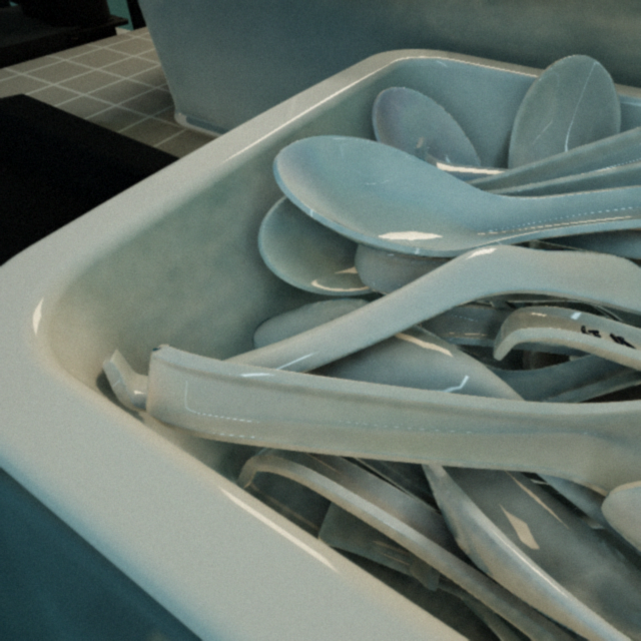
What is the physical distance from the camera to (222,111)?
0.311m

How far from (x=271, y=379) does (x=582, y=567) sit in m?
0.075

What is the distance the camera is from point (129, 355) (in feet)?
0.346

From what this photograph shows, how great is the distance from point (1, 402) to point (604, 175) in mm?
167

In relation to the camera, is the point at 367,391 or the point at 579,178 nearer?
the point at 367,391

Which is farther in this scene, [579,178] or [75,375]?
[579,178]

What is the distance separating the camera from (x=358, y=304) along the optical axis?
126 millimetres

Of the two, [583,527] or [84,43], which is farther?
[84,43]

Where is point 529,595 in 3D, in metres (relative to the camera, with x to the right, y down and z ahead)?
(0.035, 0.046, 0.072)

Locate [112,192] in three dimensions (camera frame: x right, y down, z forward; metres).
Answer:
(-0.118, -0.073, 0.245)

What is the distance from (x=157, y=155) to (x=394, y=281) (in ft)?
0.578

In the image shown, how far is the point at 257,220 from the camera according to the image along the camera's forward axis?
0.452 ft

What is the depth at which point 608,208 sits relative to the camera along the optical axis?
13.3 centimetres

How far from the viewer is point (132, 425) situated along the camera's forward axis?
6.6 centimetres

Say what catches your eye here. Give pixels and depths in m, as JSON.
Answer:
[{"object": "white spoon", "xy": [553, 447], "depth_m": 0.092}]

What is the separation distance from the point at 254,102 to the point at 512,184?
20.2cm

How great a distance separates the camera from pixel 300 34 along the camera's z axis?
0.244 metres

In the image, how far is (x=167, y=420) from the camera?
0.078 meters
